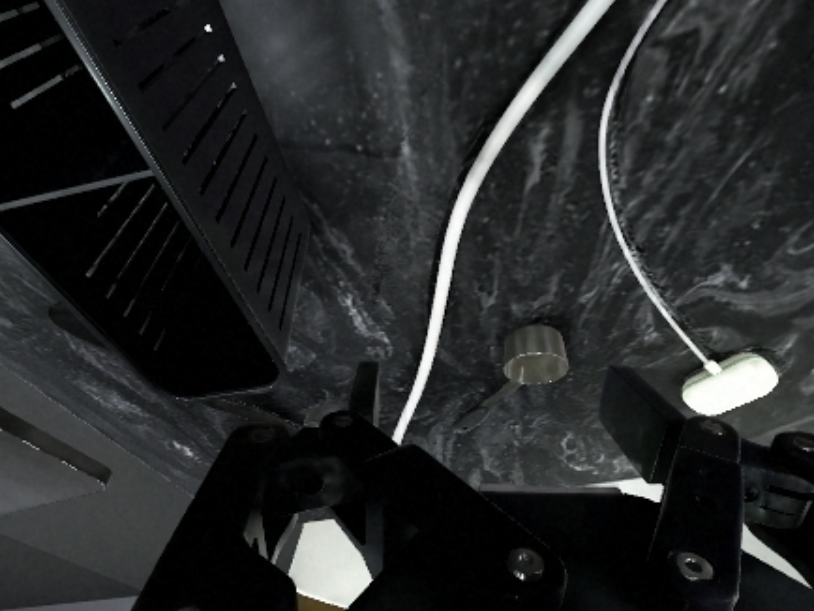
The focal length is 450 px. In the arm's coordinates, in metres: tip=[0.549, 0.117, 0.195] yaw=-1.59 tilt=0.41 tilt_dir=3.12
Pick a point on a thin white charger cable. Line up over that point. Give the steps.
Thin white charger cable: at (621, 70)
Where the gripper would land: (460, 217)
Offset right in the image ≈ 0.063 m
Offset up in the image ≈ 0.069 m
Image right, in the arm's axes = (cos(yaw), sin(yaw)) = (cos(-1.59), sin(-1.59)) = (-0.019, -1.000)
Image up, in the arm's axes = (-sin(yaw), cos(yaw)) = (1.000, -0.019)
Move = offset right × image right + offset up × image up = 0.063 × (-0.019, -1.000) + 0.069 × (1.000, -0.019) = (0.068, -0.064) m
New position = tip + move = (0.549, 0.117) + (0.068, -0.064) = (0.617, 0.053) m
Distance to move = √(0.068² + (-0.064)²) = 0.093 m
Lined up before the move (within 0.02 m)? 0.093 ≥ 0.02, so no
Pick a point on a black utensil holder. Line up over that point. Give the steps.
Black utensil holder: at (214, 152)
Where the gripper would land: (460, 217)
Offset right in the image ≈ -0.097 m
Offset up in the image ≈ 0.061 m
Image right, in the arm's axes = (cos(yaw), sin(yaw)) = (cos(-1.59), sin(-1.59)) = (-0.019, -1.000)
Image up, in the arm's axes = (-sin(yaw), cos(yaw)) = (1.000, -0.019)
Move = offset right × image right + offset up × image up = -0.097 × (-0.019, -1.000) + 0.061 × (1.000, -0.019) = (0.063, 0.096) m
New position = tip + move = (0.549, 0.117) + (0.063, 0.096) = (0.612, 0.213) m
Distance to move = √(0.063² + 0.096²) = 0.115 m
Lined up before the move (within 0.02 m)? 0.115 ≥ 0.02, so no
